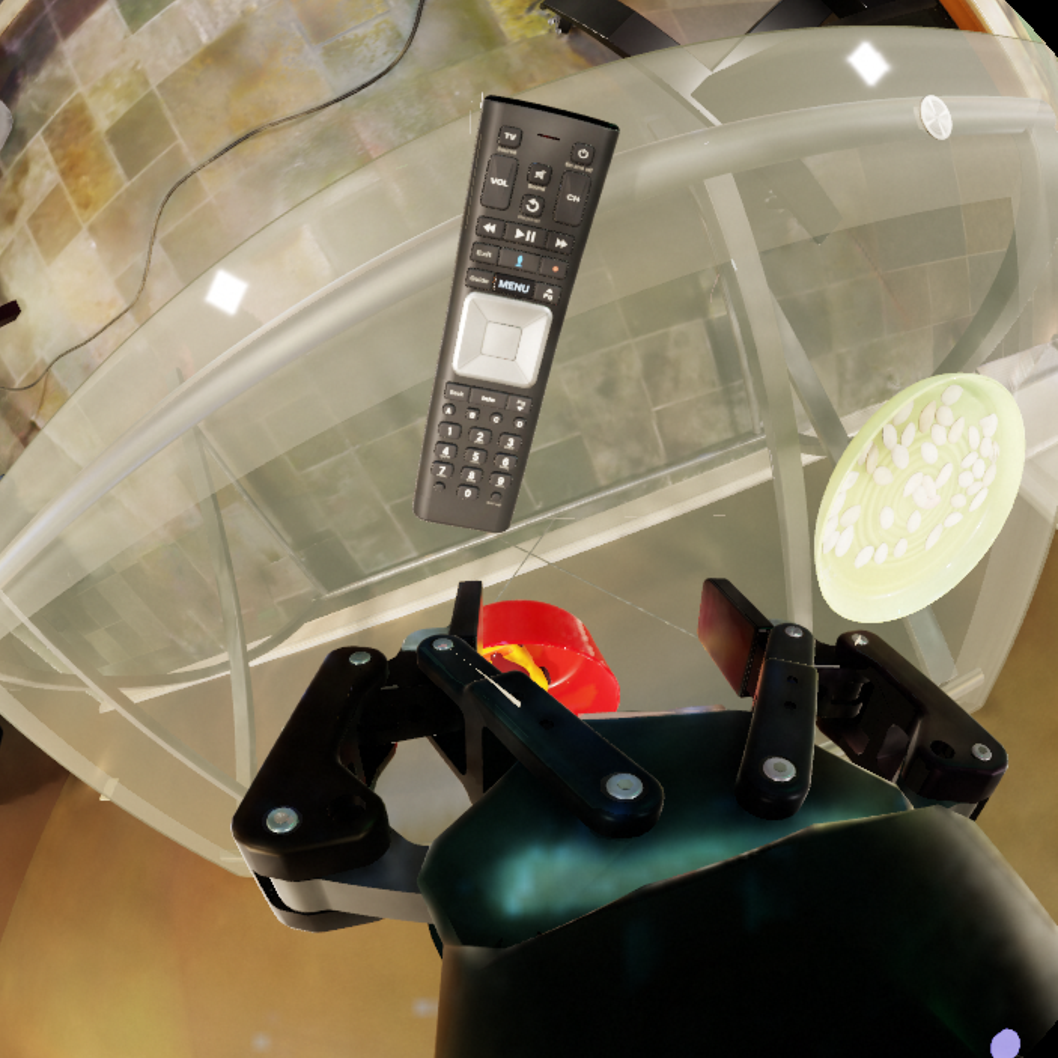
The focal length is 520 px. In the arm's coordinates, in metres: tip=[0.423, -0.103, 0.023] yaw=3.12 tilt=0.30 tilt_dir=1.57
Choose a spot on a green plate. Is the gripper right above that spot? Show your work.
Green plate: pixel (963, 548)
Where the gripper would land: (559, 454)
Gap right in the image: about 0.316 m
Gap up in the image: about -0.055 m
Image right, in the arm's axes = (cos(yaw), sin(yaw)) = (cos(3.12), sin(3.12)) = (-1.000, 0.022)
Image up, in the arm's axes = (-sin(yaw), cos(yaw)) = (-0.022, -1.000)
Move = gap right * image right + gap up * image up = 0.316 * (-1.000, 0.022) + (-0.055) * (-0.022, -1.000) = (-0.315, 0.062) m
Goal = tip + move = (0.423, -0.103) + (-0.315, 0.062) = (0.108, -0.041) m
Length of the move = sqrt((-0.315)^2 + 0.062^2) = 0.321 m
Lined up (within 0.02 m)? 0.321 >= 0.02, so no
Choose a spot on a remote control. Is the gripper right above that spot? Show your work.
Remote control: pixel (516, 163)
Where the gripper would land: (559, 454)
Gap right in the image: about -0.023 m
Gap up in the image: about 0.133 m
Image right, in the arm's axes = (cos(yaw), sin(yaw)) = (cos(3.12), sin(3.12)) = (-1.000, 0.022)
Image up, in the arm's axes = (-sin(yaw), cos(yaw)) = (-0.022, -1.000)
Move = gap right * image right + gap up * image up = -0.023 * (-1.000, 0.022) + 0.133 * (-0.022, -1.000) = (0.020, -0.134) m
Goal = tip + move = (0.423, -0.103) + (0.020, -0.134) = (0.443, -0.237) m
Length of the move = sqrt(0.020^2 + (-0.134)^2) = 0.135 m
Lined up (within 0.02 m)? 0.135 >= 0.02, so no
